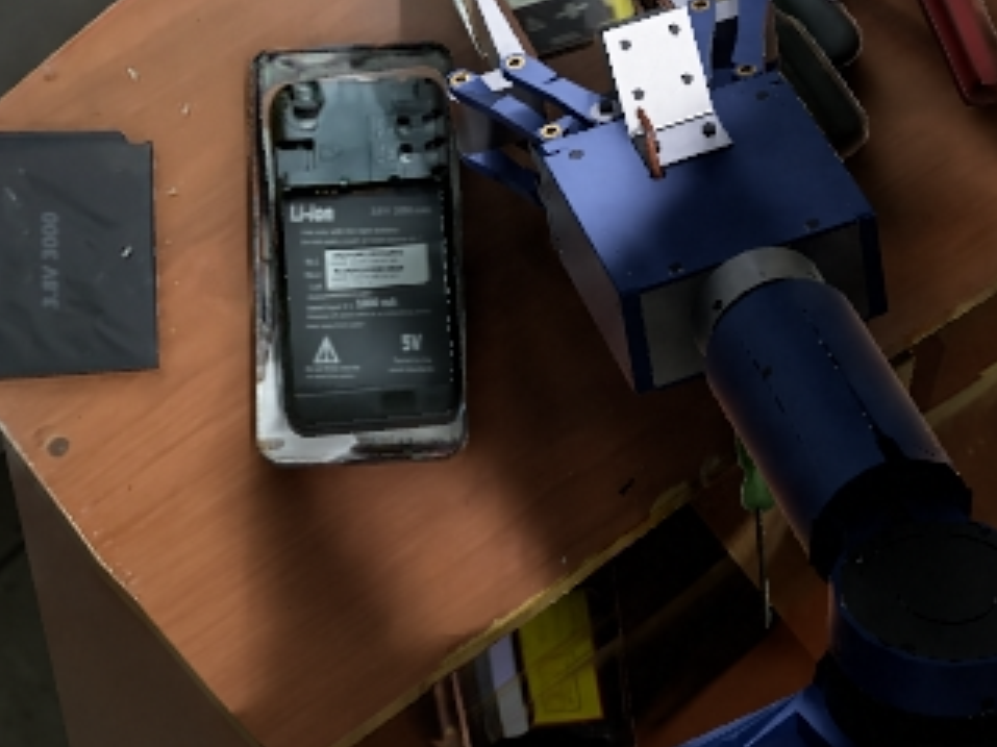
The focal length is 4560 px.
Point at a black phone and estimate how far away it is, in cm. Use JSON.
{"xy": [385, 289], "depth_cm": 150.0}
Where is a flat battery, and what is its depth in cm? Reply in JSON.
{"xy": [92, 264], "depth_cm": 151.2}
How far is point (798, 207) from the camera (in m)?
1.358
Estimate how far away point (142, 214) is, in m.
1.522
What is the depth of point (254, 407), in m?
1.489
